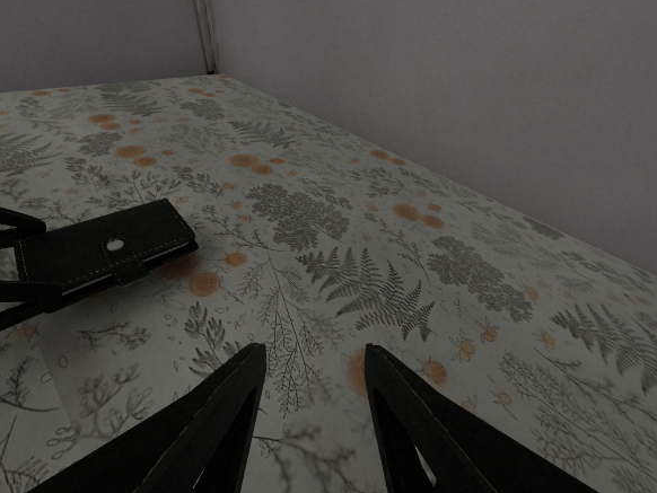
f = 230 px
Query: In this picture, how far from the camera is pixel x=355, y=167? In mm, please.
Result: Approx. 426 mm
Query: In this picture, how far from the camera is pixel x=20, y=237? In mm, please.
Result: Approx. 176 mm
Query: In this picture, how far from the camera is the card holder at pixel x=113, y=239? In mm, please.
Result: Approx. 181 mm
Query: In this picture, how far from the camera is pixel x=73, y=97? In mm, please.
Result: Approx. 458 mm
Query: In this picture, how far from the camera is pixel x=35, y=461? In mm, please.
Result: Approx. 137 mm
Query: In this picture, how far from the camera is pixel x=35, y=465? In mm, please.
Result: Approx. 137 mm
